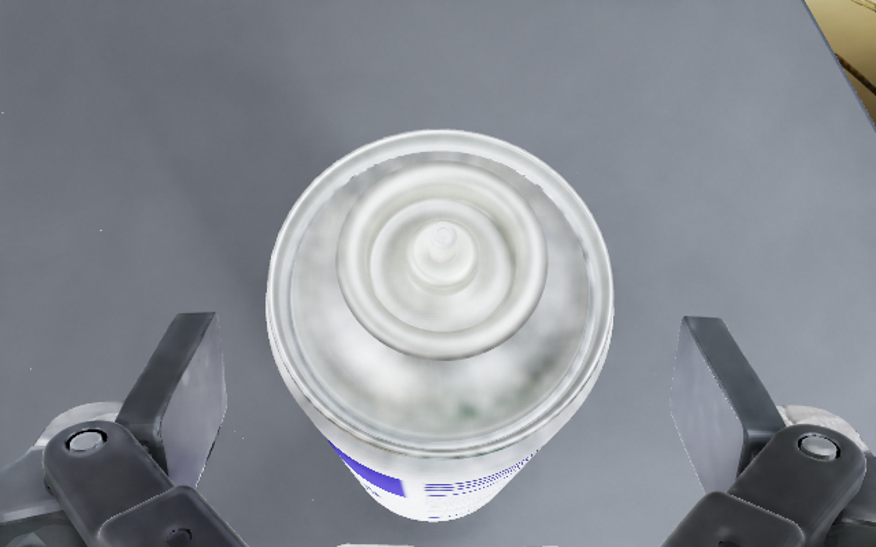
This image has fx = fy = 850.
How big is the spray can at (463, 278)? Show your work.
True size: about 5.9 cm
Opposite edges: (316, 426), (563, 179)
Size in pixels = sqrt((563 - 316)^2 + (426 - 179)^2) = 349 px
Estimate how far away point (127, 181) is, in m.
0.328
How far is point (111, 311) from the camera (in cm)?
31.1
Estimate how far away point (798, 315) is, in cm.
31.4
